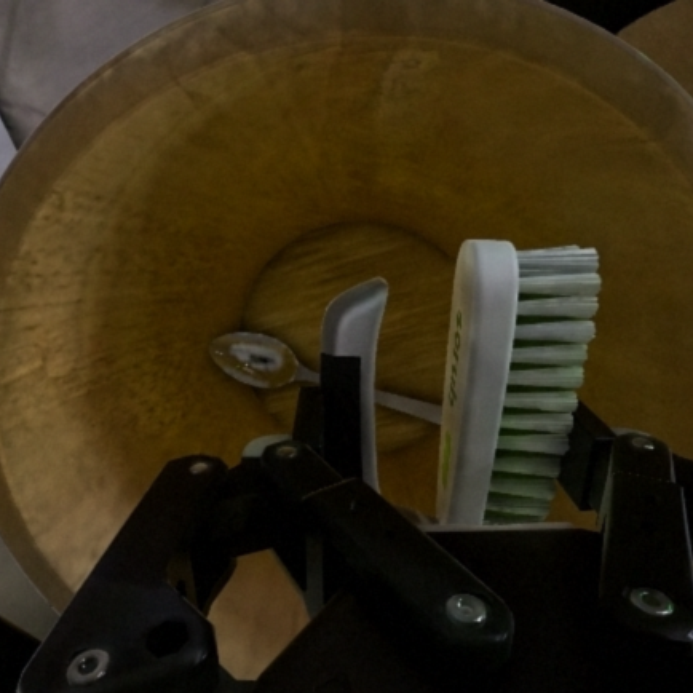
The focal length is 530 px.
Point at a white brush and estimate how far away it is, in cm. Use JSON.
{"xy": [502, 299], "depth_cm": 13.0}
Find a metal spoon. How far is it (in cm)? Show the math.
Pixel: (241, 353)
Endpoints: (258, 386), (271, 337)
Size in the image = √((271 - 258)² + (386 - 337)²) = 51 px
Actual size ≈ 3.1 cm
Distance = focal length × actual size / size in the image = 530 × 3.1 / 51 = 32.2 cm
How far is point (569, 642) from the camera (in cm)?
7.4
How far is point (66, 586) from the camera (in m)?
0.227
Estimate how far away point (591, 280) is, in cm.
12.6
